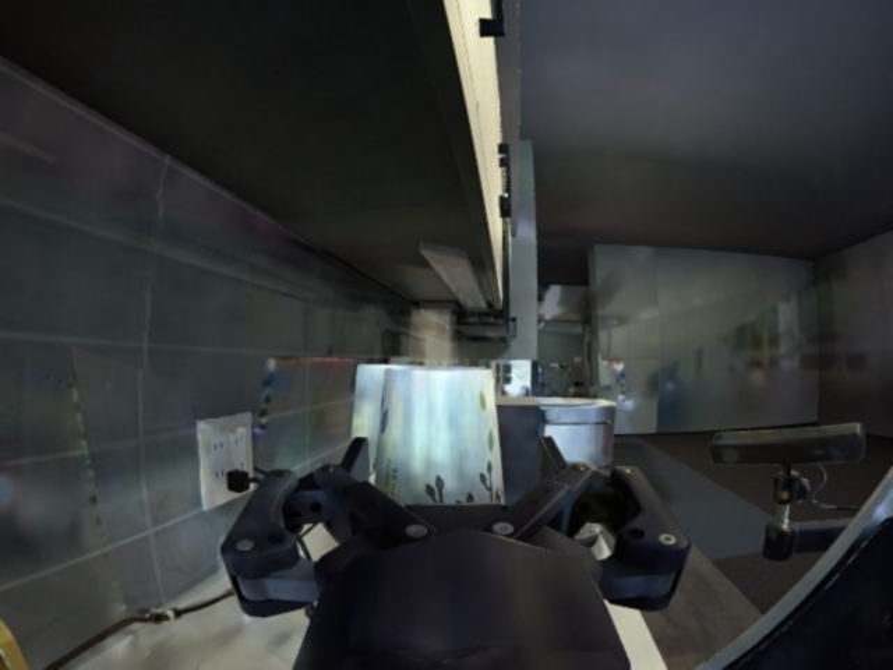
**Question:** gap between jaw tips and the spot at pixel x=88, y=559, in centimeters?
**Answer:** 37.8 cm

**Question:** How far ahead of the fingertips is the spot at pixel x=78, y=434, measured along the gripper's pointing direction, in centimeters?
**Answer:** 4.3 cm

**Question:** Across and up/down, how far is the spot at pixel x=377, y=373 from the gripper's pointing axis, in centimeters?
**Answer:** left 5.1 cm, up 2.2 cm

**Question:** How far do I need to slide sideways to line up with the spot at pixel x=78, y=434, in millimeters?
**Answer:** left 339 mm

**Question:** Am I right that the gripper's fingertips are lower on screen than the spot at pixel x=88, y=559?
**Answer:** no

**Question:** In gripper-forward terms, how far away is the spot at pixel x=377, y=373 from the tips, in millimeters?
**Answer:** 73 mm

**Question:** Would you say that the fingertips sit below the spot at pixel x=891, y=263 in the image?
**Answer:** yes

